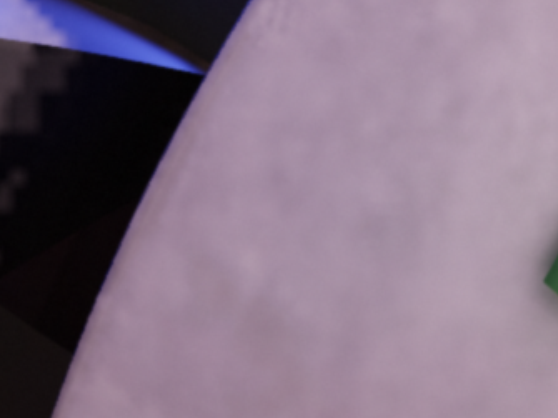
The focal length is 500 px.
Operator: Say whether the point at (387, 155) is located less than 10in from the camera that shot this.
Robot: yes
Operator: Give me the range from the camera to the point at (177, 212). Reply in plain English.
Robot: That's 5.5in.
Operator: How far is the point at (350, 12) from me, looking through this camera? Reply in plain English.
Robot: The point at (350, 12) sits about 4.9in away.
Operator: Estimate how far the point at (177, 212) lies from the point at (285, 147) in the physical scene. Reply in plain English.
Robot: About 1.4in.
